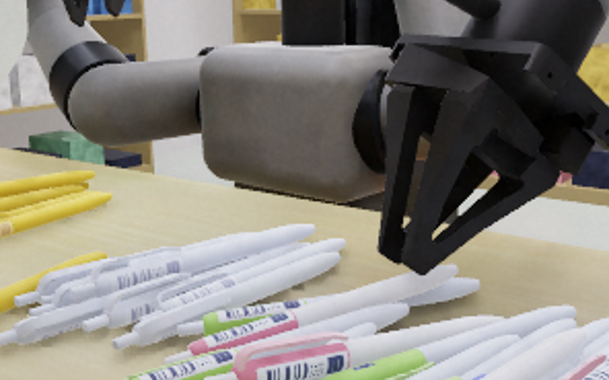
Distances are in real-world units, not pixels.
(1) Please compute the straight-line distance between the point at (319, 153) and the point at (206, 91). Roughly is fine. Write numbers in words.
Solution: Six inches
(2) In this picture, how far from the camera is the point at (319, 153)? Roughly is fine. Write numbers in words.
Solution: Twenty-nine inches
(3) Work out which of the point at (206, 91) and the point at (420, 329) is closer to the camera.
Solution: The point at (420, 329)
(4) depth check: the point at (270, 58) beyond the point at (476, 62)? Yes or no?
Solution: Yes
(5) What distance separates the point at (391, 134) from the camera? Roughly is fine. Write numbers in words.
Solution: Fifteen inches
(6) Does the gap between the lens and the point at (474, 140) exceed 30 inches? Yes or no?
Solution: No
